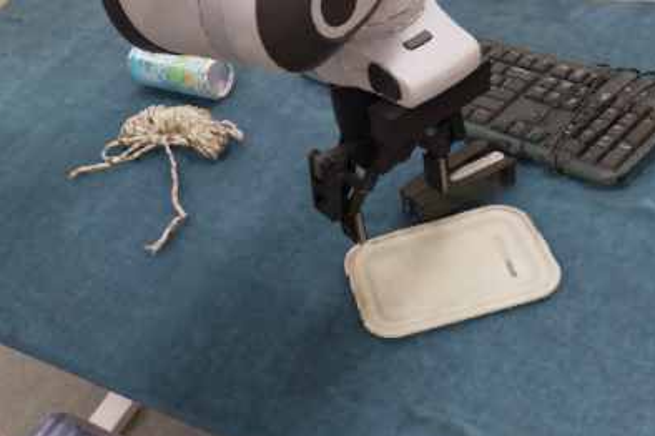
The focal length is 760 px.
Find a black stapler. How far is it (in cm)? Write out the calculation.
Location: (472, 182)
Endpoints: (402, 209), (505, 157)
Span in the image = sqrt((505 - 402)**2 + (209 - 157)**2) = 115 px
Real span ~ 11.3 cm
Depth = focal length * real span / span in the image = 760 * 11.3 / 115 = 74.7 cm
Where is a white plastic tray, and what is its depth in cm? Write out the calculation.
Location: (459, 263)
Endpoints: (354, 297), (545, 243)
Span in the image = sqrt((545 - 354)**2 + (297 - 243)**2) = 198 px
Real span ~ 17.8 cm
Depth = focal length * real span / span in the image = 760 * 17.8 / 198 = 68.3 cm
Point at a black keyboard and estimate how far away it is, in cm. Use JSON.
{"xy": [612, 117], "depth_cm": 74.7}
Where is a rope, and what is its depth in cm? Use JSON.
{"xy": [203, 142], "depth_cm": 89.0}
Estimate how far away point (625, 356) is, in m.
0.592
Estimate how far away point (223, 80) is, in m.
0.995
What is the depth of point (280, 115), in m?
0.938
